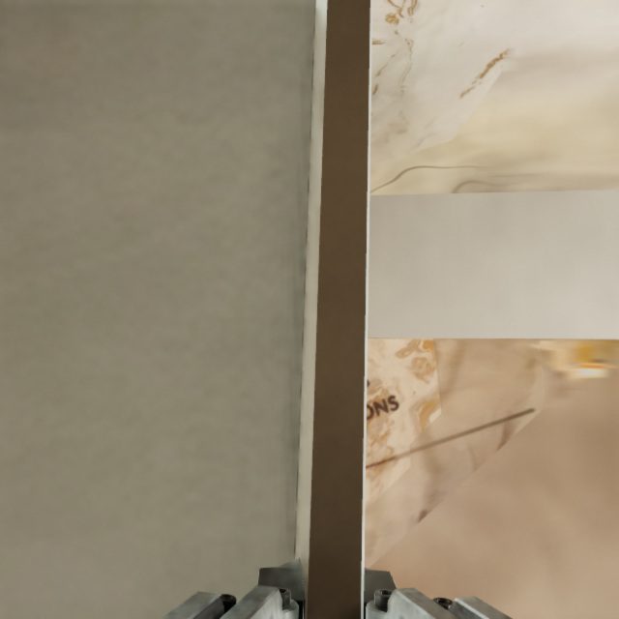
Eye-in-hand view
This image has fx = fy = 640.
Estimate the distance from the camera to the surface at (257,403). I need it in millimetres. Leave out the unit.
298
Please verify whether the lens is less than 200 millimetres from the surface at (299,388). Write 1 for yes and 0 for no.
0
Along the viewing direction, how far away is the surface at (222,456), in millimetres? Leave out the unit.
292
